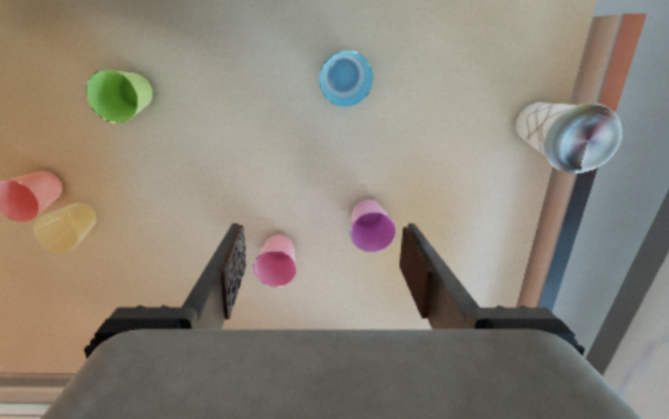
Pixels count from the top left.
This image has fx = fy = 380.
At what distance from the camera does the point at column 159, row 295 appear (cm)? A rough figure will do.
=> 77 cm
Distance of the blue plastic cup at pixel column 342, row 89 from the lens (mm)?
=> 582 mm
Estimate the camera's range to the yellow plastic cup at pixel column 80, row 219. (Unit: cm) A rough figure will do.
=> 63 cm
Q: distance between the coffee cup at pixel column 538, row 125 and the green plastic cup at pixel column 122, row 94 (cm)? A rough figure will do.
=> 65 cm
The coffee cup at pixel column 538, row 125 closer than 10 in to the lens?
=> Nope
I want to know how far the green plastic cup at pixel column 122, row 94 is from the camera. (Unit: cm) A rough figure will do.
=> 60 cm
